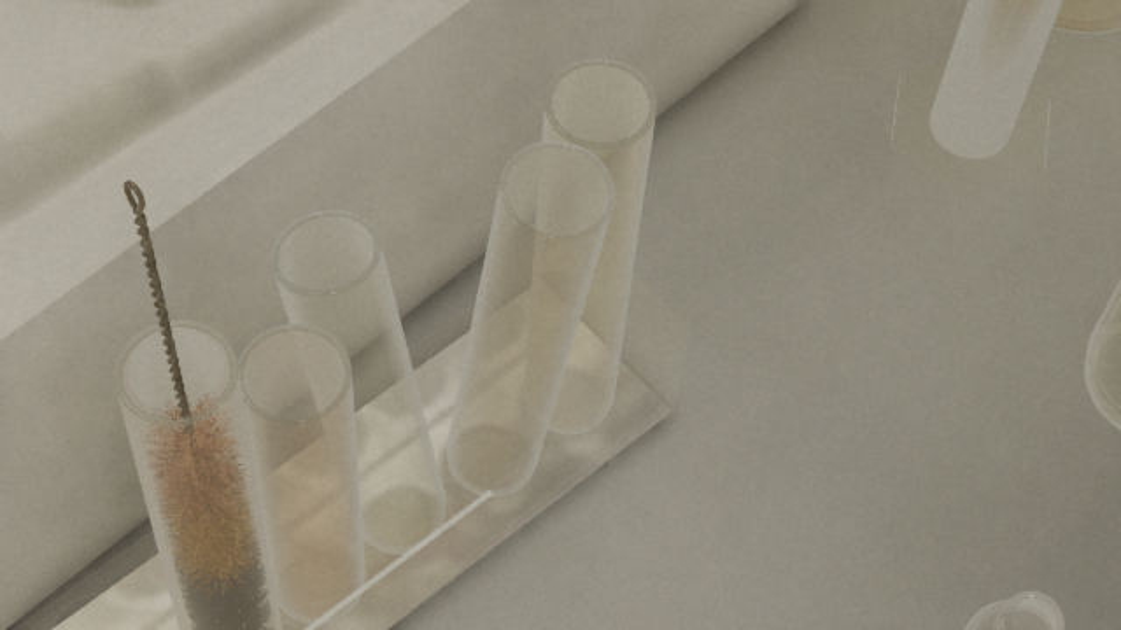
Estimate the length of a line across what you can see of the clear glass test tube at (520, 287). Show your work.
True size: about 3.0 cm
Edges: (480, 279), (585, 301)
Apparent size = sqrt((585 - 480)^2 + (301 - 279)^2) = 107 px
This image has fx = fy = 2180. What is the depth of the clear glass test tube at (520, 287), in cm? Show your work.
Distance = focal length * true size / apparent size = 2180 * 3.0 / 107 = 61.1 cm
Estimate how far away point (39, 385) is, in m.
0.611
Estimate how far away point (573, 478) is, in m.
0.732
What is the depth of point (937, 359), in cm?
76.6
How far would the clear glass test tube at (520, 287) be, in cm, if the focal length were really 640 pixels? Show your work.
Distance = focal length * true size / apparent size = 640 * 3.0 / 107 = 17.9 cm
